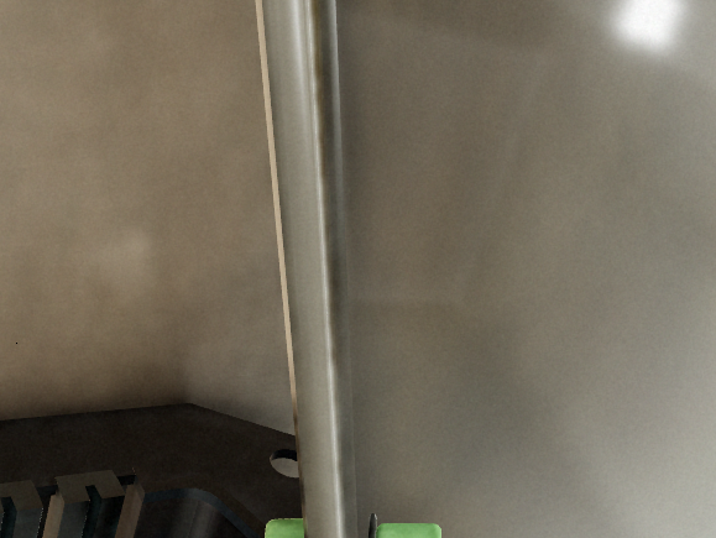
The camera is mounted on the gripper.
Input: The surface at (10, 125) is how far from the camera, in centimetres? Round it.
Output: 17 centimetres
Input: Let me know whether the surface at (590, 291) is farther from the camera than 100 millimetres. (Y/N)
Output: Y
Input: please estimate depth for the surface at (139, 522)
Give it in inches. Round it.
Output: 8 inches
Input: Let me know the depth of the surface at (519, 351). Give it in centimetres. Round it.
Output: 13 centimetres
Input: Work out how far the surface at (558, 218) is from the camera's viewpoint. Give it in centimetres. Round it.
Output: 12 centimetres
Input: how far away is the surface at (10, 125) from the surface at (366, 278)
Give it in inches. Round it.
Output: 4 inches
